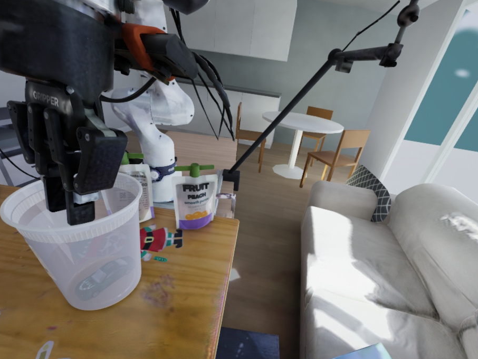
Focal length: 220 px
Not the length, the width: how wide is the drink pouch @ (196, 199), in cm?
7.5 cm
Depth of the checked cushion @ (382, 206) from the viewer, in cm?
154.5 cm
distance from the drink pouch @ (196, 199) to the checked cushion @ (382, 206), in cm?
157.2 cm
